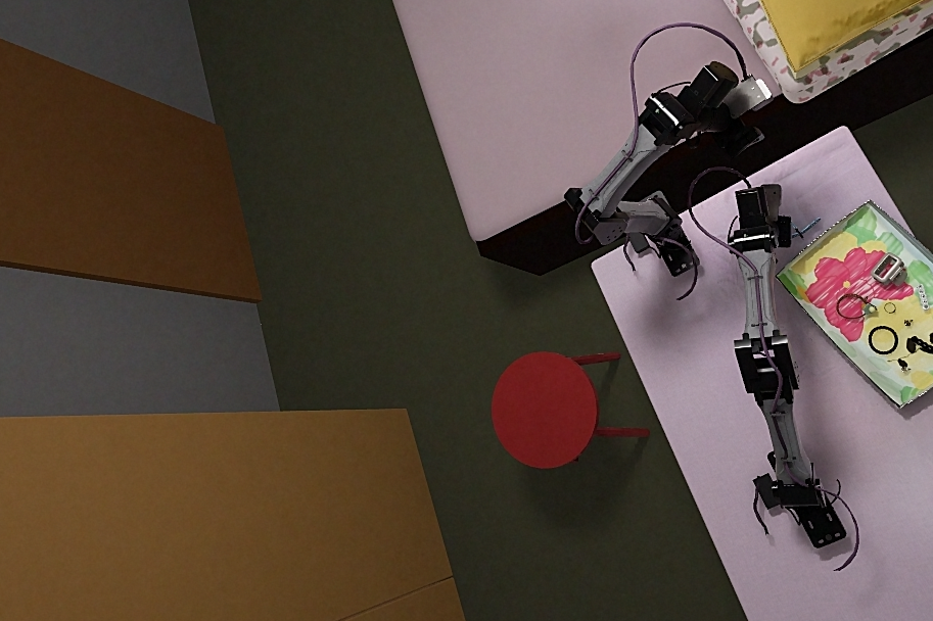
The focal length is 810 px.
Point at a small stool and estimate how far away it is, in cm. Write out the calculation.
Position in the image: (540, 431)
Edges: (542, 351), (581, 454)
Span in pixels = √((581 − 542)² + (454 − 351)²) = 110 px
Real span ≈ 30.0 cm
Depth = focal length × real span ÷ span in pixels = 810 × 30.0 ÷ 110 = 220.9 cm
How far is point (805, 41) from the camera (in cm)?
187.6
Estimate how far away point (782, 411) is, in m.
1.461
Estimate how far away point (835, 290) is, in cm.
172.4
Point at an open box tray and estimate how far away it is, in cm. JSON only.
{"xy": [817, 292], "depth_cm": 173.9}
